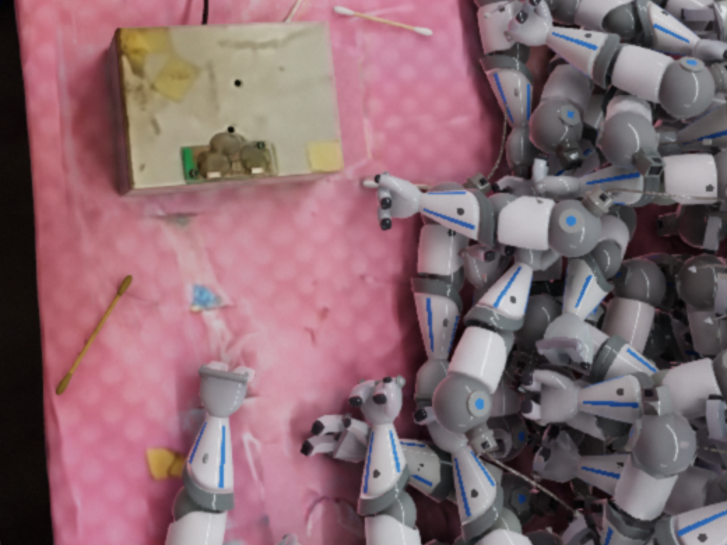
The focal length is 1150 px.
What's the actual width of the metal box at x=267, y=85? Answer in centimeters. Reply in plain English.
I'd say 12.7 centimeters.

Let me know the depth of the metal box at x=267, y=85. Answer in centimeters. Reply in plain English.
About 66.9 centimeters.

